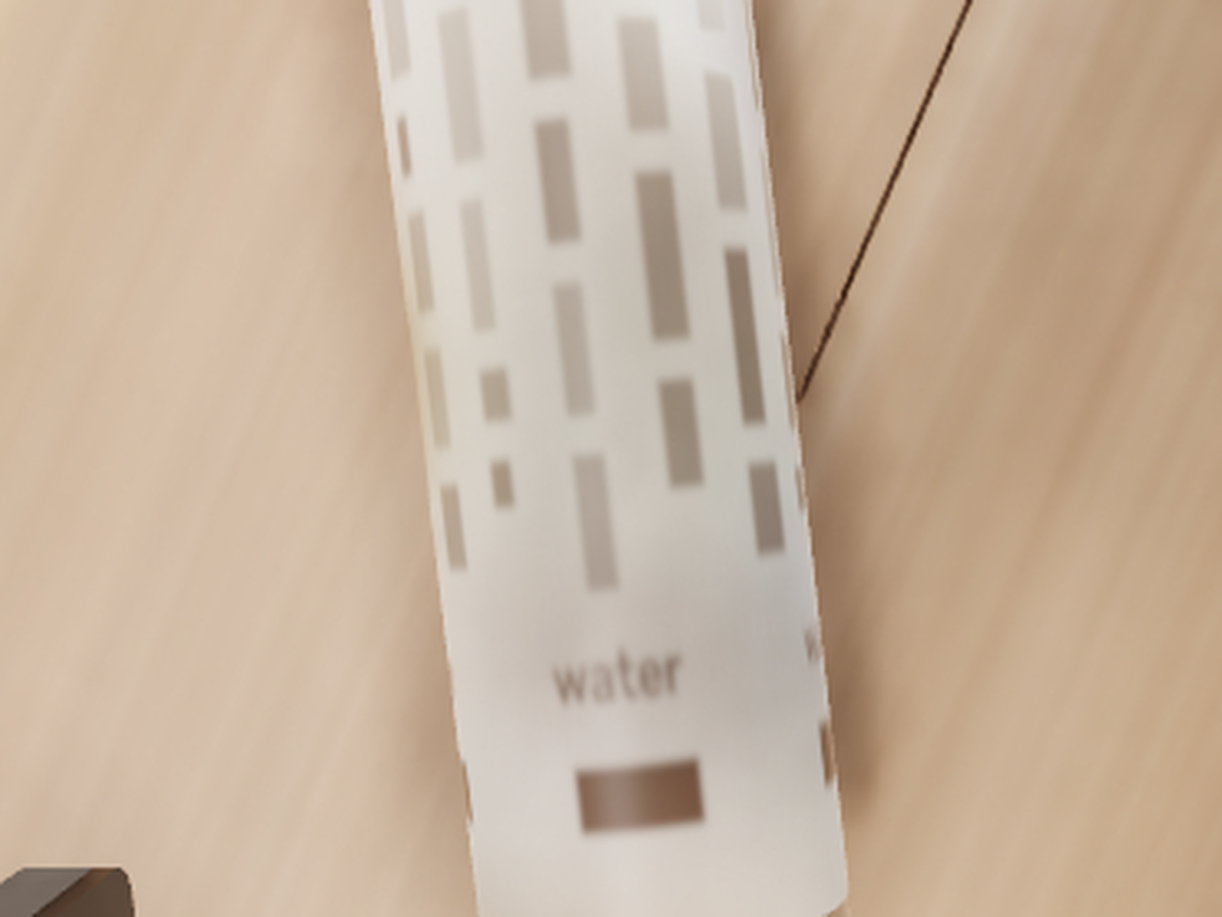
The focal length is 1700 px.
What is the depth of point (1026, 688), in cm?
25.0
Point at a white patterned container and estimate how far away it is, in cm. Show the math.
Pixel: (648, 797)
Opposite edges: (437, 557), (807, 516)
Size in pixels = √((807 - 437)² + (557 - 516)²) = 372 px
True size ≈ 4.7 cm
Depth = focal length · true size / size in pixels = 1700 · 4.7 / 372 = 21.5 cm
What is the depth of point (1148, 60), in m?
0.25
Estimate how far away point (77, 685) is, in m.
0.25
